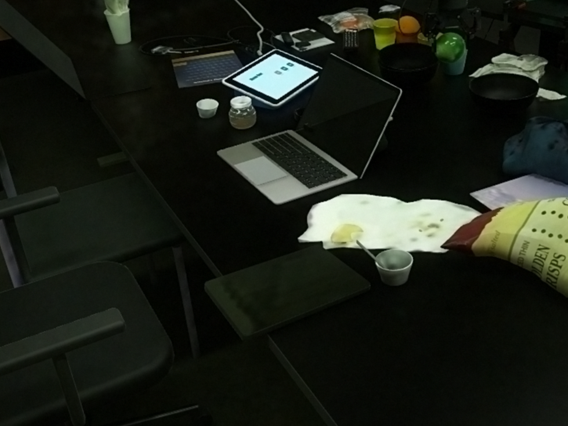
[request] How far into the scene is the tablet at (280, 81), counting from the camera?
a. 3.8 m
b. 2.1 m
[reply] b
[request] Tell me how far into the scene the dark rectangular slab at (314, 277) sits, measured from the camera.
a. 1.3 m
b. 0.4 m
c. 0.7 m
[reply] a
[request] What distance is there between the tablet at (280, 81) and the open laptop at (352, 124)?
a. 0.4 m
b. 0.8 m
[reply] a
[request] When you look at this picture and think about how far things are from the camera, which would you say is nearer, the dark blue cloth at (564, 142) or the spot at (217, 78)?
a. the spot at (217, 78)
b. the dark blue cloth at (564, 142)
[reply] b
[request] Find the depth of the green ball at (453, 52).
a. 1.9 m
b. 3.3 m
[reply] a
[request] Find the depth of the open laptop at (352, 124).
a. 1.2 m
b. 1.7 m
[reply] b
